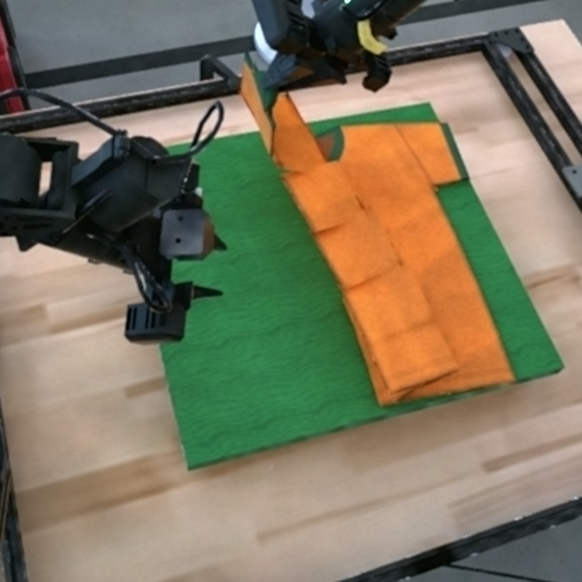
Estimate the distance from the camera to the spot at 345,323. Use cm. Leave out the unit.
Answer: 88.9
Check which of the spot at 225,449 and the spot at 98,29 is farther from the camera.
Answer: spot at 98,29
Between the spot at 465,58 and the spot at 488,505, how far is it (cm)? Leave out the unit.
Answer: 74.8
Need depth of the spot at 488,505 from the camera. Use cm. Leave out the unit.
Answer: 87.7
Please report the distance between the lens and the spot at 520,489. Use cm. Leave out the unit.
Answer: 89.0
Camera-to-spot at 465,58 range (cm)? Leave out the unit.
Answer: 125.0
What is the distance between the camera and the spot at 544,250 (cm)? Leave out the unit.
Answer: 106.8
